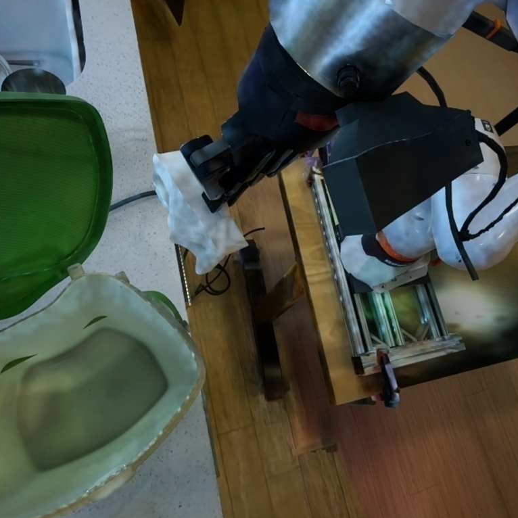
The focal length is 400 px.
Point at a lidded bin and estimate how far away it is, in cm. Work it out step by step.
Position in the image: (19, 224)
Endpoints: (62, 94), (62, 516)
Span in the image = 516 − 94 = 422 px
Real span ≈ 37.3 cm
Depth = focal length × real span ÷ span in the image = 400 × 37.3 ÷ 422 = 35.4 cm
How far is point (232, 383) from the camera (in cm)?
151.2
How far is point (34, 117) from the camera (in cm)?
29.3
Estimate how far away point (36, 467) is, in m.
0.529
